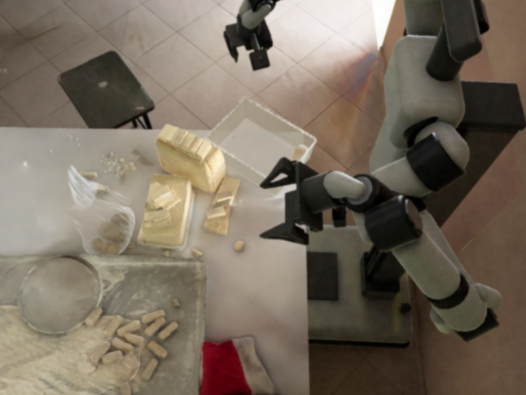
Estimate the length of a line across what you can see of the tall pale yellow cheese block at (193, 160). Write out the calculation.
Actual size ≈ 21.1 cm
Edges: (155, 141), (223, 175)
Apparent size = sqrt((223 - 155)^2 + (175 - 141)^2) = 76 px
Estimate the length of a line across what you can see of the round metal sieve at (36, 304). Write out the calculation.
Actual size ≈ 15.5 cm
Edges: (22, 281), (54, 333)
Apparent size = sqrt((54 - 22)^2 + (333 - 281)^2) = 61 px
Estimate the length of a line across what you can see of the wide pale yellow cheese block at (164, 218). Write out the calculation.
Actual size ≈ 19.4 cm
Edges: (160, 245), (172, 175)
Apparent size = sqrt((172 - 160)^2 + (245 - 175)^2) = 71 px
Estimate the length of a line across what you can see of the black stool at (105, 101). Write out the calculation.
Actual size ≈ 27.8 cm
Edges: (82, 117), (138, 80)
Apparent size = sqrt((138 - 82)^2 + (117 - 80)^2) = 67 px
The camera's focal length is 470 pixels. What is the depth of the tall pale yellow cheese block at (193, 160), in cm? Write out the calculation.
Depth = focal length * actual size / apparent size = 470 * 21.1 / 76 = 130.5 cm
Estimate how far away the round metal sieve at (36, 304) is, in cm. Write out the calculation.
Depth = focal length * actual size / apparent size = 470 * 15.5 / 61 = 119.4 cm
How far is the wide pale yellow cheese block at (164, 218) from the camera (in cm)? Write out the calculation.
Depth = focal length * actual size / apparent size = 470 * 19.4 / 71 = 128.4 cm
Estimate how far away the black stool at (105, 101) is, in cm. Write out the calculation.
Depth = focal length * actual size / apparent size = 470 * 27.8 / 67 = 195.0 cm
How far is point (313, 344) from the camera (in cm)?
185.0
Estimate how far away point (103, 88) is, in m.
1.933
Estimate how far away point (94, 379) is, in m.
1.143
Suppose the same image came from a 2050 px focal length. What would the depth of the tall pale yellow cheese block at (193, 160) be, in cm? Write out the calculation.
Depth = focal length * actual size / apparent size = 2050 * 21.1 / 76 = 569.1 cm
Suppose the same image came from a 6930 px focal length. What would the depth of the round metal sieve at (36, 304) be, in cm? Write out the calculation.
Depth = focal length * actual size / apparent size = 6930 * 15.5 / 61 = 1760.9 cm
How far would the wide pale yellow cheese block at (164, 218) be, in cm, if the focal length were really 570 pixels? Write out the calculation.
Depth = focal length * actual size / apparent size = 570 * 19.4 / 71 = 155.7 cm
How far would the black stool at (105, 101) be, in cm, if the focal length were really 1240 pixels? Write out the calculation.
Depth = focal length * actual size / apparent size = 1240 * 27.8 / 67 = 514.5 cm
